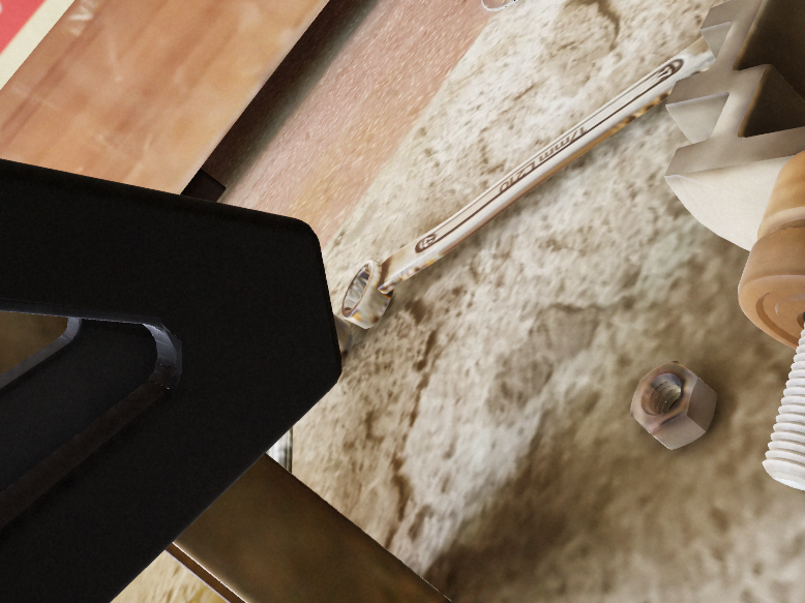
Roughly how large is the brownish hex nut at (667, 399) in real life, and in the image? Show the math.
Actual size ≈ 2.0 cm
Edge pixels: (642, 377), (705, 432)
Size in the image = √((705 - 642)² + (432 - 377)²) = 84 px
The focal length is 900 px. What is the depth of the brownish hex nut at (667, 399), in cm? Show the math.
Distance = focal length × actual size / size in the image = 900 × 2.0 / 84 = 21.4 cm
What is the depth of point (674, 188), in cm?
18.4
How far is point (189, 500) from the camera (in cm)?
6.7
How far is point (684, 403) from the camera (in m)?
0.197
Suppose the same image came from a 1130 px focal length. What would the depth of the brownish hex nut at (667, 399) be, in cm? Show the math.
Distance = focal length × actual size / size in the image = 1130 × 2.0 / 84 = 26.9 cm
